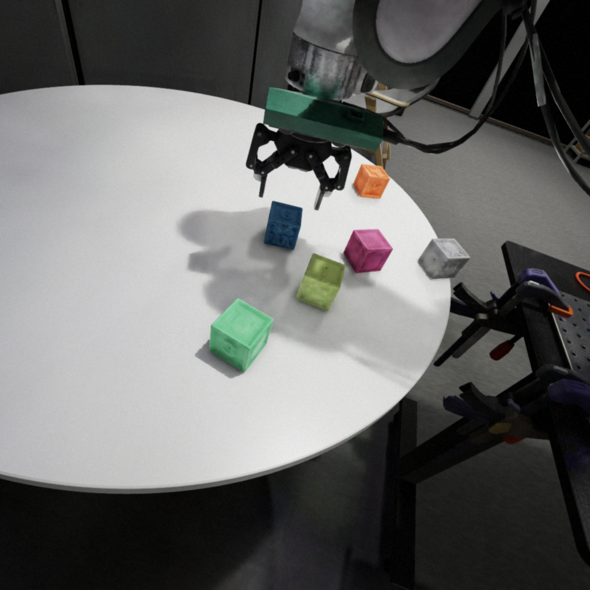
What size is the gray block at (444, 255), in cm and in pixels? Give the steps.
True span ≈ 8.1 cm
Opposite edges: (429, 275), (456, 241)
Apparent span = sqrt((456 - 429)^2 + (275 - 241)^2) = 43 px
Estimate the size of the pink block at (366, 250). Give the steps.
True span ≈ 8.9 cm
Opposite edges: (343, 252), (392, 248)
Apparent span = sqrt((392 - 343)^2 + (252 - 248)^2) = 49 px
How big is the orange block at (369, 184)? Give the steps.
True span ≈ 8.1 cm
Opposite edges: (364, 197), (377, 165)
Apparent span = sqrt((377 - 364)^2 + (197 - 165)^2) = 35 px
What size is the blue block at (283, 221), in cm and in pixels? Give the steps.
True span ≈ 7.5 cm
Opposite edges: (278, 247), (288, 204)
Apparent span = sqrt((288 - 278)^2 + (247 - 204)^2) = 44 px
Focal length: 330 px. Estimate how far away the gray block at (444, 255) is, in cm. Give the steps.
Distance from the camera = focal length * true span / apparent span = 330 * 8.1 / 43 = 62.2 cm
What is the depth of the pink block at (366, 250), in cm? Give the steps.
Distance from the camera = focal length * true span / apparent span = 330 * 8.9 / 49 = 59.9 cm
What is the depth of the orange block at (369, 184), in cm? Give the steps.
Distance from the camera = focal length * true span / apparent span = 330 * 8.1 / 35 = 76.4 cm
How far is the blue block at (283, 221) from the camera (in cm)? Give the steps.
Distance from the camera = focal length * true span / apparent span = 330 * 7.5 / 44 = 56.2 cm
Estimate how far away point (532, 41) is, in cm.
25.7
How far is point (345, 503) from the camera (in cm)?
101.2
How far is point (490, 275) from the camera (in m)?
2.060
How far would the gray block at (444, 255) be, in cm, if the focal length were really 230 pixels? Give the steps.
Distance from the camera = focal length * true span / apparent span = 230 * 8.1 / 43 = 43.3 cm
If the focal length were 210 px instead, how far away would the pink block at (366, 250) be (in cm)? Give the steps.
Distance from the camera = focal length * true span / apparent span = 210 * 8.9 / 49 = 38.1 cm
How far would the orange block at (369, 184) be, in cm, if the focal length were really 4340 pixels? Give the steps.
Distance from the camera = focal length * true span / apparent span = 4340 * 8.1 / 35 = 1004.4 cm
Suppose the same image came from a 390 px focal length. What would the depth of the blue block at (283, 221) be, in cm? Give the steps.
Distance from the camera = focal length * true span / apparent span = 390 * 7.5 / 44 = 66.5 cm
